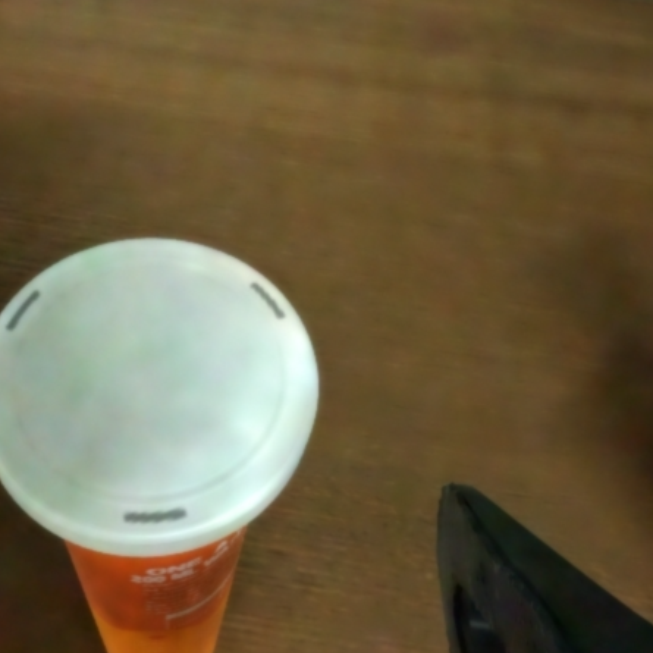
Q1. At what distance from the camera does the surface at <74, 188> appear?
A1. approximately 10.1 inches

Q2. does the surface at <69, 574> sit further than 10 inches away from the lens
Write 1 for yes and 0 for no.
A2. 0

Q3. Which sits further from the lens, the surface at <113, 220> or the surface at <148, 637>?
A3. the surface at <113, 220>

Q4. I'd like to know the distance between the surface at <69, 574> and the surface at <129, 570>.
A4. approximately 4.7 inches

